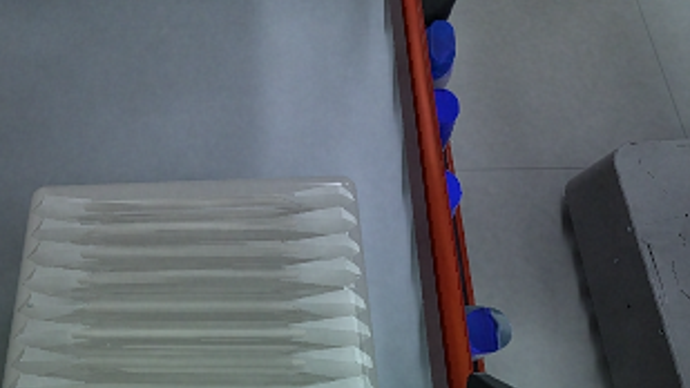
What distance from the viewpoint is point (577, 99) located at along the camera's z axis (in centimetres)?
142.4

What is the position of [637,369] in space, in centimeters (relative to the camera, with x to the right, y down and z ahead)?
(46.9, 29.1, 110.7)

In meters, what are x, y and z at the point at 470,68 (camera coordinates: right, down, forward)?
(0.287, -0.337, 1.423)

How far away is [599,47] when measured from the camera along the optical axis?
4.844 feet

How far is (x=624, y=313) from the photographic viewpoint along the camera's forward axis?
1.128 m

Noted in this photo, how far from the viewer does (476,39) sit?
1.452m

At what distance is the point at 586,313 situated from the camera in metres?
1.268

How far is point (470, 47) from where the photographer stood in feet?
4.730

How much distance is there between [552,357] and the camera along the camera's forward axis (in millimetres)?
1232

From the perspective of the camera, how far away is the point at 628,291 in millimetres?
1109

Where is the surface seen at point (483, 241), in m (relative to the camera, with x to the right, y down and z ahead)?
(0.272, 0.094, 1.288)

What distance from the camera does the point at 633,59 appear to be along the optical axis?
58.06 inches
